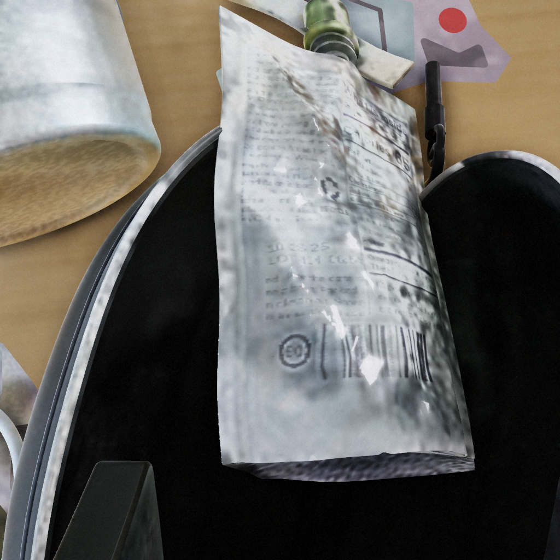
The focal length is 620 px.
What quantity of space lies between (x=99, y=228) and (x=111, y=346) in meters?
0.046

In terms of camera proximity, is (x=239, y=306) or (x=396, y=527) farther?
(x=396, y=527)

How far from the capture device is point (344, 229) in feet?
0.436

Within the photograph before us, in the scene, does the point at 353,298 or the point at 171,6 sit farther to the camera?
the point at 171,6

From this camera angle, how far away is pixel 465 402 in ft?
0.459

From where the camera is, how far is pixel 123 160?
14.6 centimetres

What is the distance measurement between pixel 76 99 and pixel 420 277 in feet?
0.272

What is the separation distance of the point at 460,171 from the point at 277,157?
0.052m

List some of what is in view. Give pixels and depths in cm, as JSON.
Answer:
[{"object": "sachet", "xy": [301, 261], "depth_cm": 12.7}]

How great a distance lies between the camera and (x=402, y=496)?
15.8 centimetres

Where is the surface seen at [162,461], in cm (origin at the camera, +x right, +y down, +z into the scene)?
(-3.0, 4.6, 15.8)

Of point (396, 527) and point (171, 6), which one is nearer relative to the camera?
point (396, 527)

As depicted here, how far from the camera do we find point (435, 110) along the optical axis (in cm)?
17.5

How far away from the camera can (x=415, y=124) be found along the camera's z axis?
0.180 metres

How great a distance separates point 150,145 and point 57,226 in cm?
4.7

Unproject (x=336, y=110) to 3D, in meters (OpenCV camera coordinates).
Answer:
(0.014, -0.042, 0.152)

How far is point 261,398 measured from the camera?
11.5cm

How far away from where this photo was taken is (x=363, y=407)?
0.383 feet
